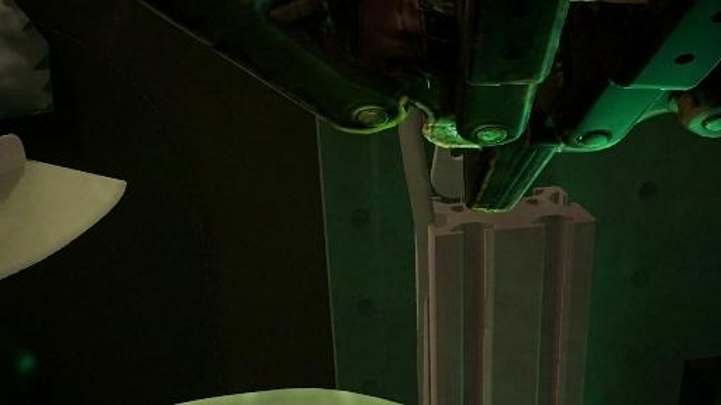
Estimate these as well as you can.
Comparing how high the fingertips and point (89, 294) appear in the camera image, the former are higher.
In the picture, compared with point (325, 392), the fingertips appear higher.
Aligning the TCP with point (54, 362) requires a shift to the left.
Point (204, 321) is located 9.0 cm from the end effector's fingertips.
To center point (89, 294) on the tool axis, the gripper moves 10.1 cm left and 1.8 cm down.
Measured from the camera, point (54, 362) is 20.3 cm away.
